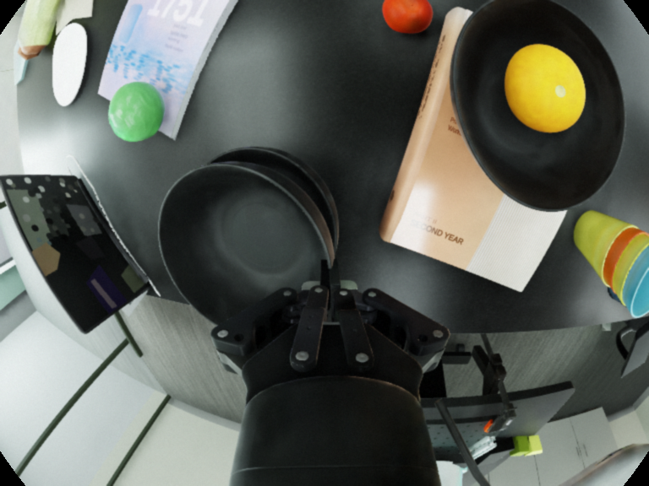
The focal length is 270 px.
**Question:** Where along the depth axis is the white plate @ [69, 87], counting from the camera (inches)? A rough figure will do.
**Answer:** 11 in

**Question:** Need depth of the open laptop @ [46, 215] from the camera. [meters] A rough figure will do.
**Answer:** 0.26 m

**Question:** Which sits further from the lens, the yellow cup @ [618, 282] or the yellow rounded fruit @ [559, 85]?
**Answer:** the yellow cup

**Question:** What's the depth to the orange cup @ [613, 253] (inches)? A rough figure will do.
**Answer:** 6 in

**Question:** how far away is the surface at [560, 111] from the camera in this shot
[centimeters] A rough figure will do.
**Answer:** 12 cm

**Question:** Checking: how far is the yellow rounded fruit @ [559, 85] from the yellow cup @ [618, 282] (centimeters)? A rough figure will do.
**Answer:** 20 cm

